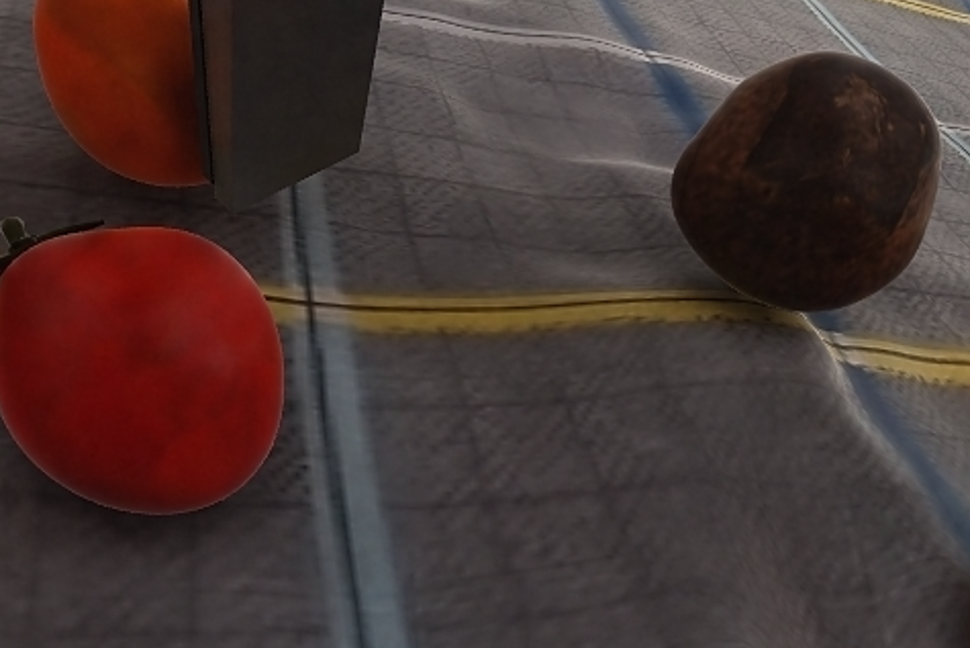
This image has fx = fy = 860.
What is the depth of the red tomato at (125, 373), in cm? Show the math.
Real size: about 2.9 cm
Opposite edges: (122, 510), (129, 229)
Size in the image = sqrt((129 - 122)^2 + (510 - 229)^2) = 281 px
Distance = focal length * real size / size in the image = 860 * 2.9 / 281 = 8.9 cm
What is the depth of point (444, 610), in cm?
10.6
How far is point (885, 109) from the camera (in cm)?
13.2
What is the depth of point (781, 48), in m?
0.283
